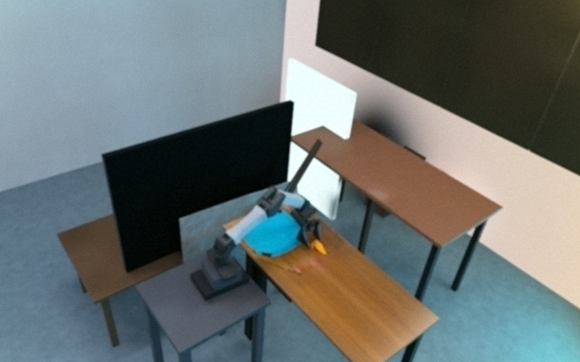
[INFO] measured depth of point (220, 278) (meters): 2.1
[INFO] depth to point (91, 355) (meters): 2.6
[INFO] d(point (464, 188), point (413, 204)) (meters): 0.4
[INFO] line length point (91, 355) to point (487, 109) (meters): 2.9
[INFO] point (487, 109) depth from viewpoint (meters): 3.1
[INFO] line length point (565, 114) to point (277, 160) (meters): 1.7
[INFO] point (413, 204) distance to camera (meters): 2.7
